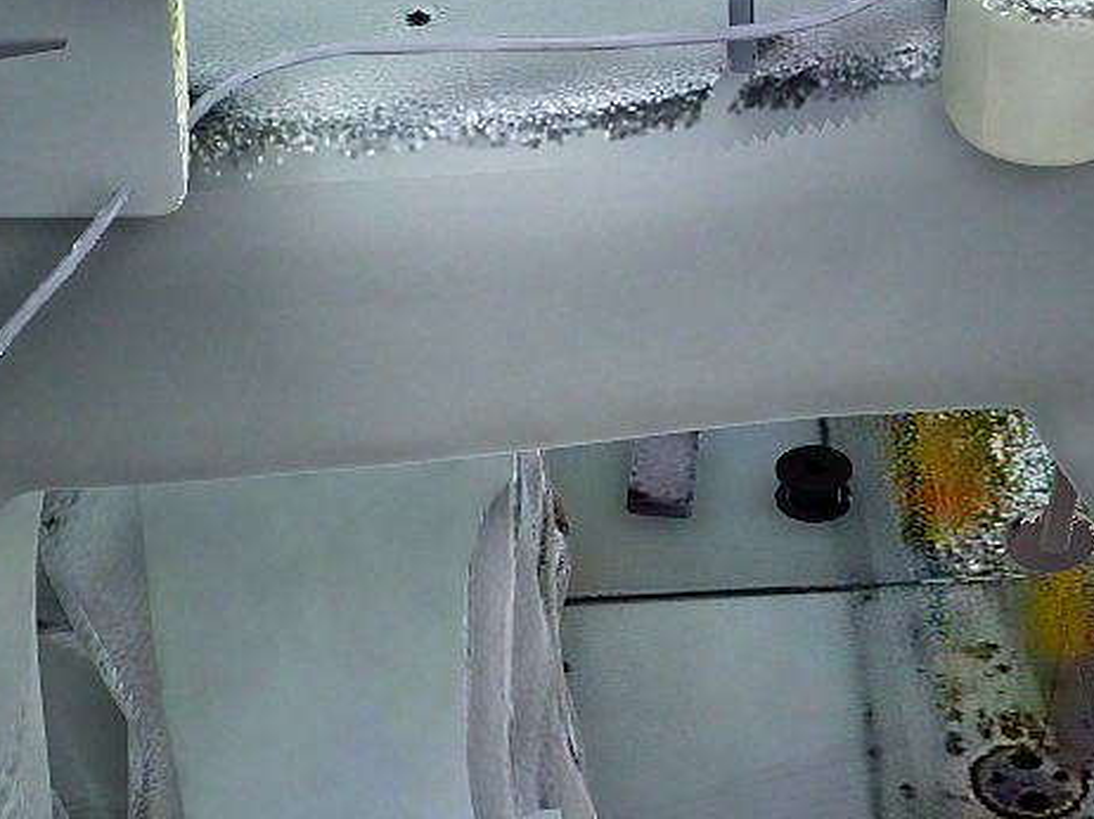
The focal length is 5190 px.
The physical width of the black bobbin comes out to 0.6 inches.
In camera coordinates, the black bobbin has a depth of 46.9 inches.
